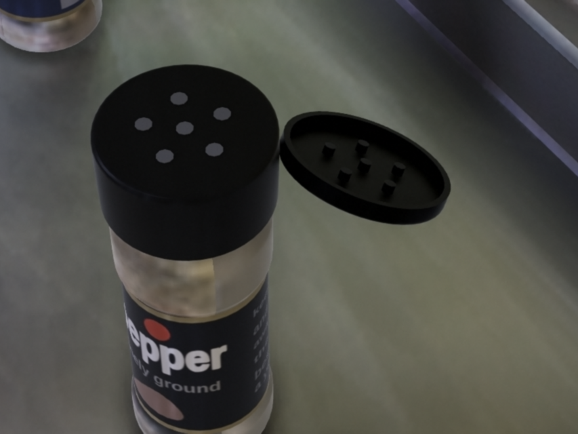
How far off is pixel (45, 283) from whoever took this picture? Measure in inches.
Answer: 17.5 in from the camera.
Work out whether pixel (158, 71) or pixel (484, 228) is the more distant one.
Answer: The more distant is pixel (484, 228).
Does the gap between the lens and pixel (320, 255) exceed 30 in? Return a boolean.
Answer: false
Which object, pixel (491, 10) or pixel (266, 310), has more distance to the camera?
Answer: pixel (491, 10)
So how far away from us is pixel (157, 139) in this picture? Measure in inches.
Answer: The depth is 13.0 in.
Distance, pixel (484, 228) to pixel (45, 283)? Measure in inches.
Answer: Around 5.2 in, point to point.
